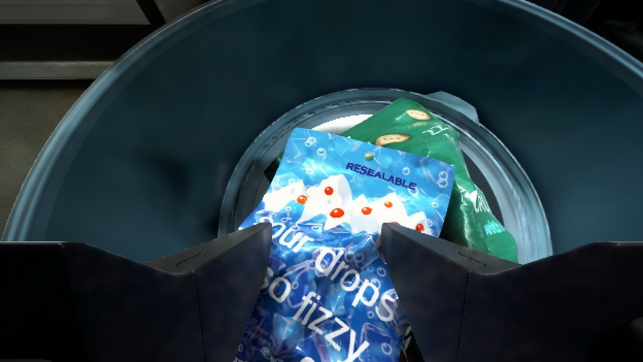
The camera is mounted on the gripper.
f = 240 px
How distant is the spot at (375, 288) from the spot at (521, 123)? (in cm) ~17.2 cm
Checking: how far is the spot at (432, 194) from the spot at (7, 210)? (in cm) ~35.5 cm
Am I right that the spot at (172, 97) is closer to the camera than the spot at (432, 194), or not? Yes or no? no
Is the gap between the camera and the spot at (267, 304) smaller than 20 cm? Yes or no? yes
The spot at (7, 210) farther than the spot at (261, 229) by? (in cm) ~13.7 cm
distance the spot at (267, 304) and the spot at (261, 229)
(in cm) ~3.0 cm
Distance from camera: which is greater, the spot at (521, 123) or the spot at (375, 288)? the spot at (521, 123)
